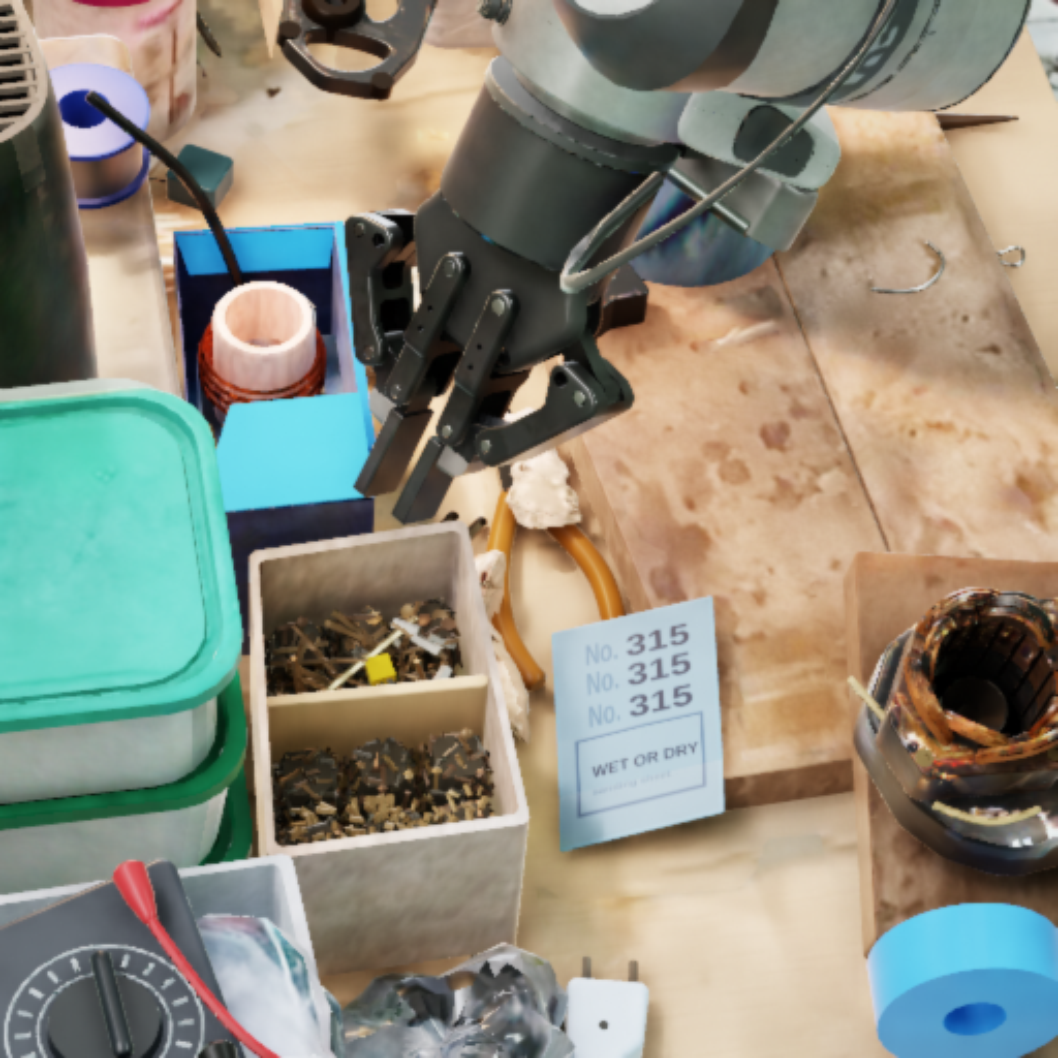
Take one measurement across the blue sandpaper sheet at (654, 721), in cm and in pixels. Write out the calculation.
True span ≈ 6.9 cm
Edge pixels: (556, 727), (720, 718)
Span in pixels = √((720 - 556)² + (727 - 718)²) = 164 px
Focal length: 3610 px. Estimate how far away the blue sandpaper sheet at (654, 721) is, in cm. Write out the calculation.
Depth = focal length · true span / span in pixels = 3610 · 6.9 / 164 = 151.9 cm
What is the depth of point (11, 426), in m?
1.28
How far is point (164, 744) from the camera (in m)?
1.25
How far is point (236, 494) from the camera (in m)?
1.41
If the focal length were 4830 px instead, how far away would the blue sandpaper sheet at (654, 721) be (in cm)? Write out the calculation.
Depth = focal length · true span / span in pixels = 4830 · 6.9 / 164 = 203.2 cm
